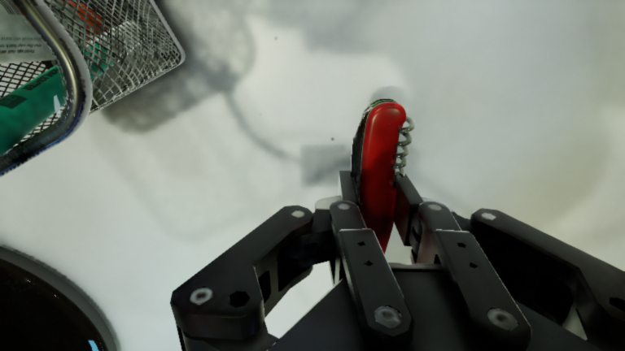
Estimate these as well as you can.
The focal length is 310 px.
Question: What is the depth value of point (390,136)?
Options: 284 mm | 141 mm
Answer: 141 mm

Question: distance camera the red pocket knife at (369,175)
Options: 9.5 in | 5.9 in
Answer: 5.9 in

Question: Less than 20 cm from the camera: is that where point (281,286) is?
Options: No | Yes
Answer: Yes

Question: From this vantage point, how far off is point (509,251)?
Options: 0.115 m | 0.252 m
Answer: 0.115 m

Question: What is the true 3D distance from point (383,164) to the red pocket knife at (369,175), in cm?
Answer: 0.9 cm

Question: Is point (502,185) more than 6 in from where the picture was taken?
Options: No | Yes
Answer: Yes

